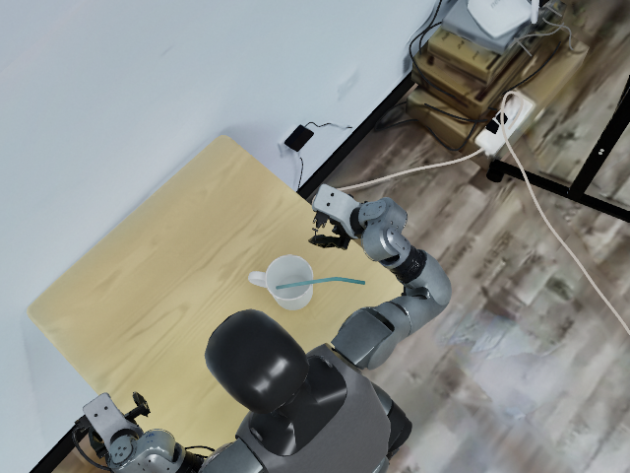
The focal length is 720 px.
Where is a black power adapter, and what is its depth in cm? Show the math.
Pixel: (298, 137)
Edges: (290, 147), (307, 128)
Apparent span = sqrt((307 - 290)**2 + (147 - 128)**2) = 25 px
Real span ~ 7.3 cm
Depth = focal length * real span / apparent span = 720 * 7.3 / 25 = 210.2 cm
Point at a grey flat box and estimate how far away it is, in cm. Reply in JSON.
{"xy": [458, 25], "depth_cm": 220.1}
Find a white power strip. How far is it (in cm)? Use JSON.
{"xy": [489, 143], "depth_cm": 230.2}
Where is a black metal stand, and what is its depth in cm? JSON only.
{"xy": [606, 147], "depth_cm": 196.0}
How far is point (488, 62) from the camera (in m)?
2.201
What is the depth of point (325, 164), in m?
2.355
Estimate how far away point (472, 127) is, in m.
2.357
